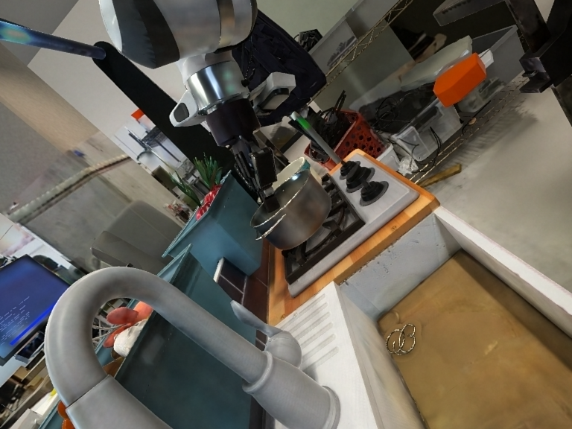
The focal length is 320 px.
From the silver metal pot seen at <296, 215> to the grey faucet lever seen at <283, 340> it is 0.175 m.
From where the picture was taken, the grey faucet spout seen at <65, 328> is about 0.156 m away.
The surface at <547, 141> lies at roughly 1.146 m from the camera.
